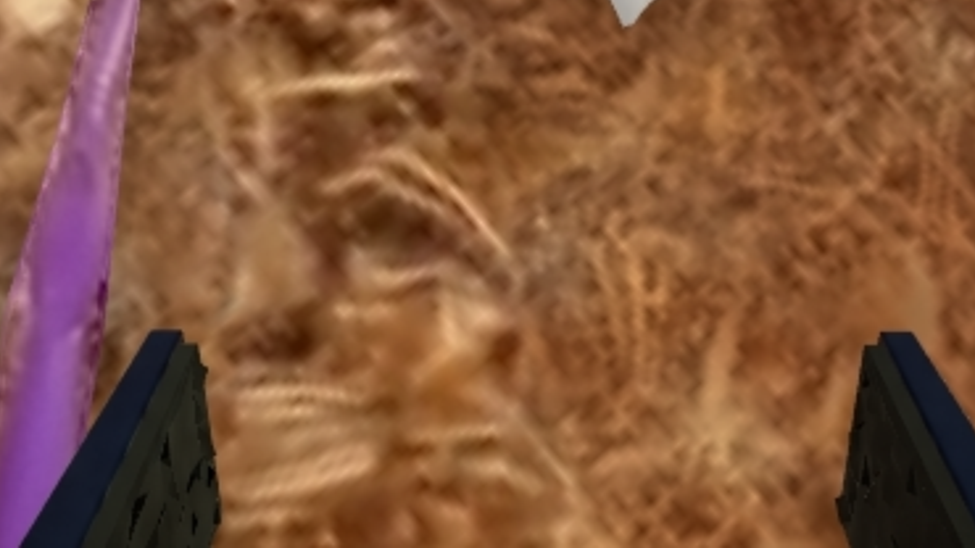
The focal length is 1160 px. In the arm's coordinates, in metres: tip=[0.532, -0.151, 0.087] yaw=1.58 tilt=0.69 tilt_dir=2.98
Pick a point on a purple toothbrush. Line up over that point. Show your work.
Purple toothbrush: pixel (69, 227)
Spot straight below the gripper: (479, 435)
Gap right in the image ≈ -0.066 m
Gap up in the image ≈ 0.032 m
Image right, in the arm's axes = (cos(yaw), sin(yaw)) = (cos(1.58), sin(1.58)) = (-0.009, 1.000)
Image up, in the arm's axes = (-sin(yaw), cos(yaw)) = (-1.000, -0.009)
Move = gap right * image right + gap up * image up = -0.066 * (-0.009, 1.000) + 0.032 * (-1.000, -0.009) = (-0.031, -0.066) m
New position = tip + move = (0.532, -0.151) + (-0.031, -0.066) = (0.501, -0.217) m
Distance to move = sqrt((-0.031)^2 + (-0.066)^2) = 0.073 m
Lined up already (within 0.02 m)? 0.073 >= 0.02, so no
